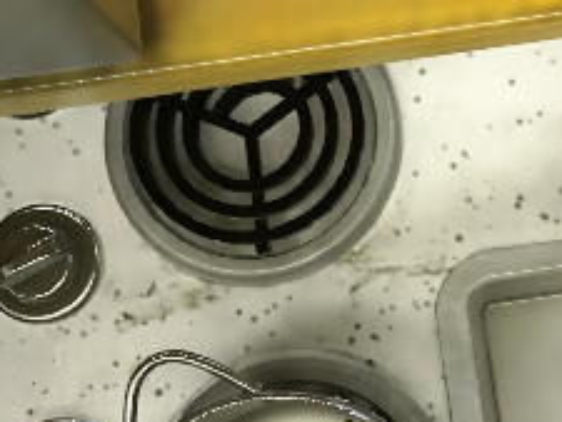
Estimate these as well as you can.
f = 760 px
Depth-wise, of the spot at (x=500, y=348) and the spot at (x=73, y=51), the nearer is the spot at (x=73, y=51).
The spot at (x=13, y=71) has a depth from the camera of 4 inches.
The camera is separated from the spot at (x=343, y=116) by 14 inches.
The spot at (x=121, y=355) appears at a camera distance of 14 inches.
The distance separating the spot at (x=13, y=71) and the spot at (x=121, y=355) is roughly 11 inches.
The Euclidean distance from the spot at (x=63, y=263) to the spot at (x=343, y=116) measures 5 inches.
